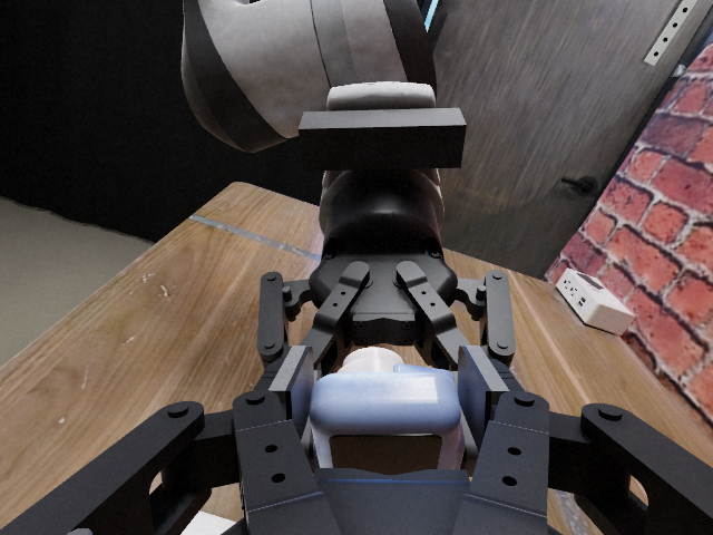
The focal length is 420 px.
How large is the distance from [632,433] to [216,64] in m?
0.300

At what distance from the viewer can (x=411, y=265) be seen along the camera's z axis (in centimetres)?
22.7

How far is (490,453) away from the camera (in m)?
0.080

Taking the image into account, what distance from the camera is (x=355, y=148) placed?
234 mm

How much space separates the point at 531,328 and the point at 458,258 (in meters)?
0.215

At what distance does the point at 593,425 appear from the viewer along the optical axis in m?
0.098

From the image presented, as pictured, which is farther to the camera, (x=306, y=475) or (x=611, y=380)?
(x=611, y=380)

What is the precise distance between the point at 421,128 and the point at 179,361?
28.2 centimetres

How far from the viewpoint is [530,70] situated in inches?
69.50

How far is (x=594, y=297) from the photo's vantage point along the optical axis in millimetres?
719

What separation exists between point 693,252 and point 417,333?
2.197 ft

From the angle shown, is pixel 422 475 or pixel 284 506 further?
pixel 422 475

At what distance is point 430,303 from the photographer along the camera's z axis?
0.209 m

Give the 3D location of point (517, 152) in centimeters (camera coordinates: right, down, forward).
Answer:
(73.2, -52.4, 191.2)

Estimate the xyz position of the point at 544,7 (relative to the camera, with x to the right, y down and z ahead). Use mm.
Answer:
(743, -1029, 1665)

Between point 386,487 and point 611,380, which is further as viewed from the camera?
point 611,380

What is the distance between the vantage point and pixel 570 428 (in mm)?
105
